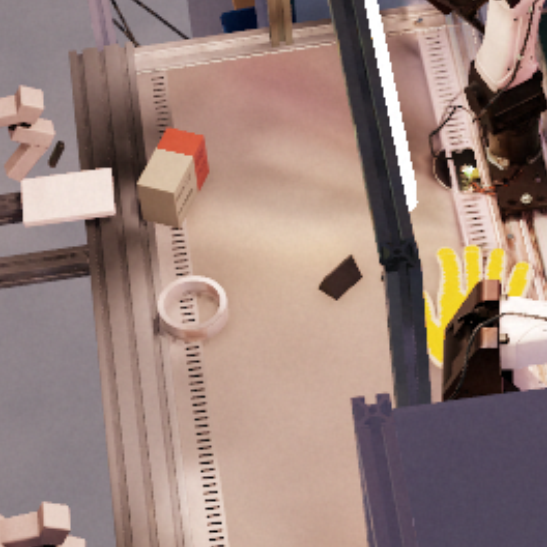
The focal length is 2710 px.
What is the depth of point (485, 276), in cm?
336.0
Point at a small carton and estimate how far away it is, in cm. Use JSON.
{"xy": [177, 164], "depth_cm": 348.6}
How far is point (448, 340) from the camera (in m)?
2.87
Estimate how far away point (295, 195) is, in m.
3.51
